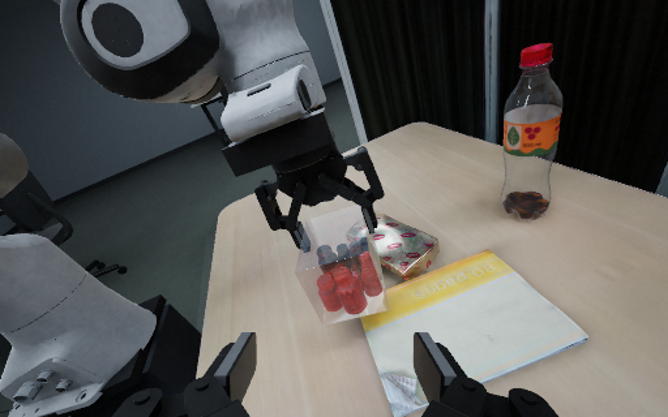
Give the range difference of the clear bottle @ (542, 115) relative to point (253, 24). 11.1 cm, approximately.
What's the distance from my viewpoint to the clear box @ (328, 250)? Looks like 29.4 cm.
Which is the closer of the two, point (638, 77) or point (334, 327)? The nearer one is point (334, 327).
Point (262, 331) is further than point (138, 408) by how much? Depth difference is 32.2 cm.
Does the gap between the lens and point (514, 331) exceed 20 cm? (Y/N) Y.
